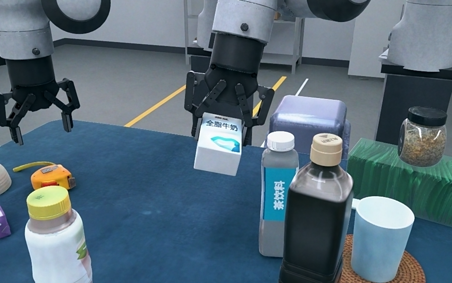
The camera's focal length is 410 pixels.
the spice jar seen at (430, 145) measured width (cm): 8.4
